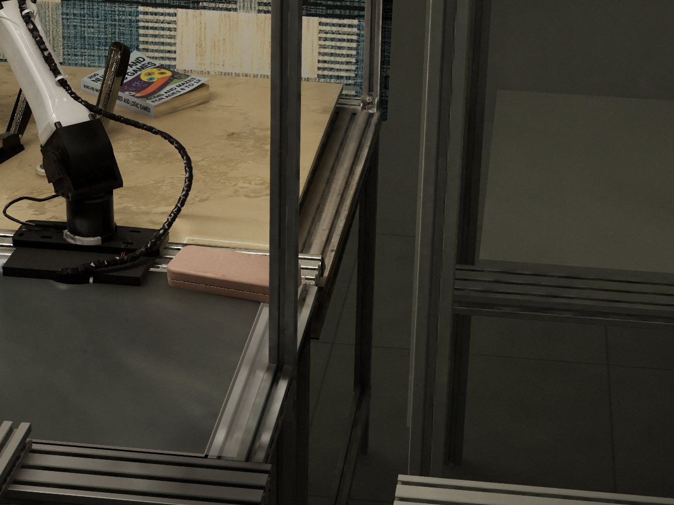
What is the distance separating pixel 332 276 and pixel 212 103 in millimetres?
535

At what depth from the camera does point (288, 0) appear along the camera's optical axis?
1.69 meters

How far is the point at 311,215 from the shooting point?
2.38 m

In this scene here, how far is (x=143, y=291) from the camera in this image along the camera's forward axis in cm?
202.5

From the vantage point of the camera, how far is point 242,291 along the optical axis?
200.3cm

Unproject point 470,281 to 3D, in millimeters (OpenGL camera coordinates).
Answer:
(173, -38, -2071)

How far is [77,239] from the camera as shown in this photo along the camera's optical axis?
82.32 inches

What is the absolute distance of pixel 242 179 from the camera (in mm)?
2370

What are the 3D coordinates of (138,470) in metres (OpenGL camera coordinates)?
(-0.206, -0.227, -1.657)

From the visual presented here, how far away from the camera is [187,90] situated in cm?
263.0

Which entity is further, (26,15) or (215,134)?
(215,134)

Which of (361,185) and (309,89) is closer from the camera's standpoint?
(361,185)

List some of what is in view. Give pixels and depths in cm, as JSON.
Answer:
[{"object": "pink case", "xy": [235, 281], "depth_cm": 199.9}, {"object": "black stapler", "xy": [6, 148], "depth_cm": 242.2}, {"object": "book", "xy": [142, 82], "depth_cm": 268.0}]

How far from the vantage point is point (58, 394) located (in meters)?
1.79

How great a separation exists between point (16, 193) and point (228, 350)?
567 millimetres

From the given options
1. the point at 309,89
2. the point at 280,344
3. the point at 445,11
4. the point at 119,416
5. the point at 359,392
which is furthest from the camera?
the point at 359,392

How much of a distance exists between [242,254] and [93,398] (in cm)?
34.7

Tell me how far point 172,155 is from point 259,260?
0.47 m
